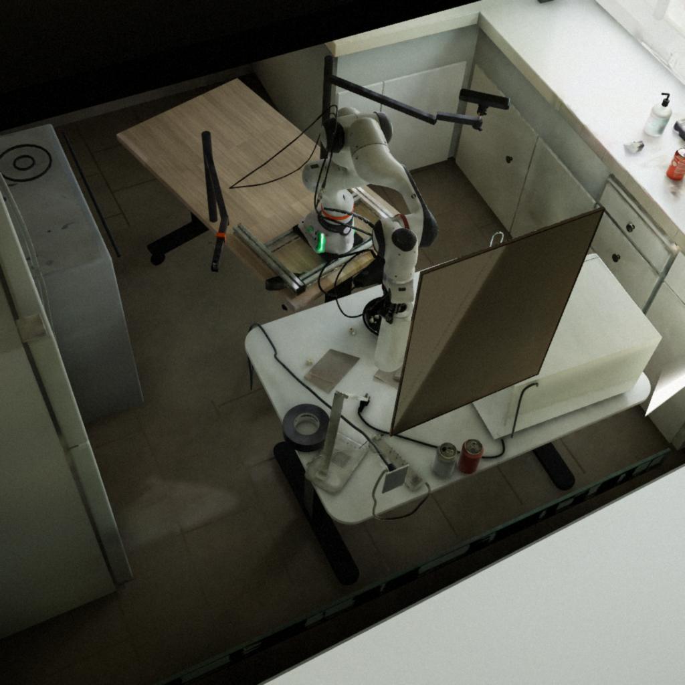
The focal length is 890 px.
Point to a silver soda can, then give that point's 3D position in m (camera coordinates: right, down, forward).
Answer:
(443, 462), at (0.304, 0.363, 2.693)

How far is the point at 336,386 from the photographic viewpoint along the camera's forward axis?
295.5 centimetres

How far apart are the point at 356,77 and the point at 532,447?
6.414 feet

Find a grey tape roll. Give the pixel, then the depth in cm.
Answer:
(290, 419), 281.4 cm

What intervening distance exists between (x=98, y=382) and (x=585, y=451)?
2.015 m

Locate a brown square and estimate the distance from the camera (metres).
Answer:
[335,368], 2.995 metres

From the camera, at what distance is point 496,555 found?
343.2cm

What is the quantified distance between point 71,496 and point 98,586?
0.676 metres

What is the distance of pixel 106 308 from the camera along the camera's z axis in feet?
10.511

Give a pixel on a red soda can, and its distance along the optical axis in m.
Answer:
(469, 465), 2.736 m

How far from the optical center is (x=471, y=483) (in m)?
3.613

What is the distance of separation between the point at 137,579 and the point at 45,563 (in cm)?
51.5

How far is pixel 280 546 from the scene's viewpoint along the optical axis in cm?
340.7

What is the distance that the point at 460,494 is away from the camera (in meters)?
3.581

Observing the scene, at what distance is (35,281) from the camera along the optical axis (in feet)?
9.703

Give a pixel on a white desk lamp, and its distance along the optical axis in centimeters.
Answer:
(331, 479), 273.6 centimeters

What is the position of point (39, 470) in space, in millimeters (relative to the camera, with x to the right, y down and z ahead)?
(-832, 351, 2445)

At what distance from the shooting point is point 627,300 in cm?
283.3

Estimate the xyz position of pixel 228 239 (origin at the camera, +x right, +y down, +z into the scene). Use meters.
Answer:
(-0.425, -0.385, 3.320)

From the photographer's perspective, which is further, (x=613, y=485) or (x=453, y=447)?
(x=613, y=485)

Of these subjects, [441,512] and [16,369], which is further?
[441,512]

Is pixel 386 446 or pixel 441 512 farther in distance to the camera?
pixel 441 512
